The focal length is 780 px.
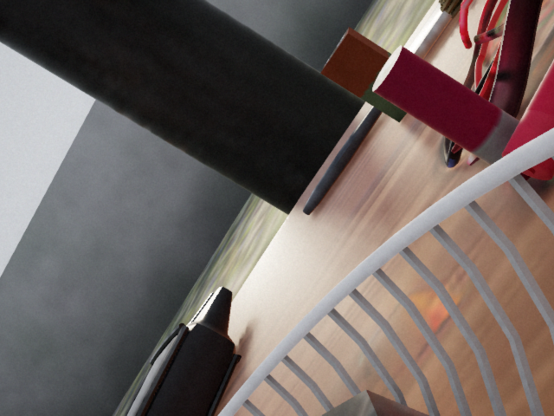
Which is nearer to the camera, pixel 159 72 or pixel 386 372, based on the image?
pixel 386 372

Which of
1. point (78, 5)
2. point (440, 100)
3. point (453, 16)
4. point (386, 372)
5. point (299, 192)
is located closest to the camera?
point (386, 372)

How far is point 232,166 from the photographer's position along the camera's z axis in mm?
699

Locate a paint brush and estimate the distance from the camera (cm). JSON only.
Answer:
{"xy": [370, 116], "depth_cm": 44.7}

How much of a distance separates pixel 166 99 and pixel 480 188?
58.4 centimetres

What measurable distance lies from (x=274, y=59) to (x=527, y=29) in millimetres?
470

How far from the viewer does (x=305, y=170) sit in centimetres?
68.2

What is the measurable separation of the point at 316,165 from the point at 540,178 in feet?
1.576

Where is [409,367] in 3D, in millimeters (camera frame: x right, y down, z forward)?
(24, 29, 143)

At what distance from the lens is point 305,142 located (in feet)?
2.217

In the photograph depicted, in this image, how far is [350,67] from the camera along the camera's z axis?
38.8cm

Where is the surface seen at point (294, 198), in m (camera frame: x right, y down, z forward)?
(0.016, -0.008, 0.701)

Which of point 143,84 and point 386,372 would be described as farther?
point 143,84

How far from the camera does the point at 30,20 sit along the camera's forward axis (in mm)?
656

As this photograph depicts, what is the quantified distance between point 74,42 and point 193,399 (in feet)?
1.185

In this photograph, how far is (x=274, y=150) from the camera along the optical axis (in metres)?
0.678

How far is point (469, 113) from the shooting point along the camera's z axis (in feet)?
0.678

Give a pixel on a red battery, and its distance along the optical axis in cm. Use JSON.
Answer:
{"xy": [454, 102], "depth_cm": 20.6}

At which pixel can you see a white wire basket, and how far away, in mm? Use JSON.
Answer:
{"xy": [525, 156], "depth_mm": 96}

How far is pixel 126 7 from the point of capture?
2.146ft

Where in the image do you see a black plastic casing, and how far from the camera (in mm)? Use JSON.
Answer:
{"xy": [202, 352], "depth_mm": 434}
